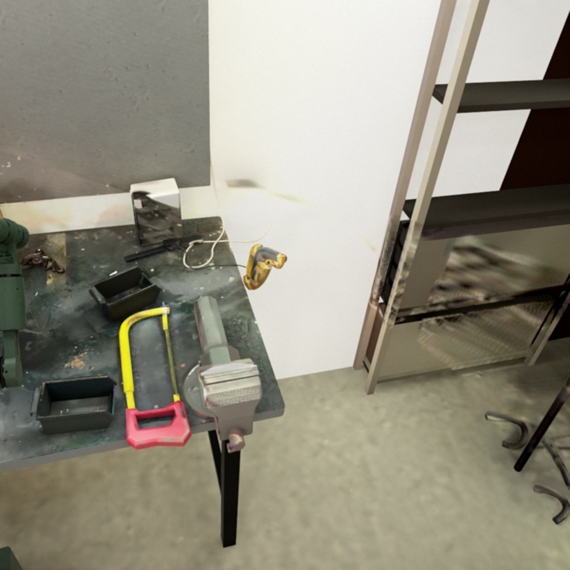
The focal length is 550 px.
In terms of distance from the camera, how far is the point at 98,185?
172.8 centimetres

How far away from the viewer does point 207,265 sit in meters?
1.713

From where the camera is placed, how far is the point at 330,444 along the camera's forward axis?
2.430 metres

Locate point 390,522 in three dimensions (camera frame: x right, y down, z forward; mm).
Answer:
(417, 940, 2187)

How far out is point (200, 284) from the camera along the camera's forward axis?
164.6 centimetres

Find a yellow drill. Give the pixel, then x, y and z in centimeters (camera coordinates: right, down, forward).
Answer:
[260,268], at (-6.8, -4.8, 156.0)

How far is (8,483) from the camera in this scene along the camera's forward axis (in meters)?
2.180

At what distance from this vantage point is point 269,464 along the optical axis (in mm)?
2334

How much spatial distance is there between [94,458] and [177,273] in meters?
1.077

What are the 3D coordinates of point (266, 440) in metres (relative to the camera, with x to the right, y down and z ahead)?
(-0.081, 0.680, 2.419)

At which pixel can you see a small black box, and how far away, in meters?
[129,276], 1.574 meters

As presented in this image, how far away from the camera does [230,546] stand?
207.0cm

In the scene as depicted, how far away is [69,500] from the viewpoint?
7.060ft

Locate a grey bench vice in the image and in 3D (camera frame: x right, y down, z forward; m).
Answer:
(216, 365), at (-0.154, 0.180, 1.242)

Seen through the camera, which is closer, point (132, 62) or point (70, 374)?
point (70, 374)

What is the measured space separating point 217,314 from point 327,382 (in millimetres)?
1345

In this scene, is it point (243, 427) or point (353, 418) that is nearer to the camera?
point (243, 427)

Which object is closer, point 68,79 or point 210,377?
point 210,377

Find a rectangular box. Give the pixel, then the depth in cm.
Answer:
[155, 227], 172.8 cm

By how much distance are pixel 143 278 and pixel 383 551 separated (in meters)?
1.388

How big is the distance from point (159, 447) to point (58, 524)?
47.0 centimetres
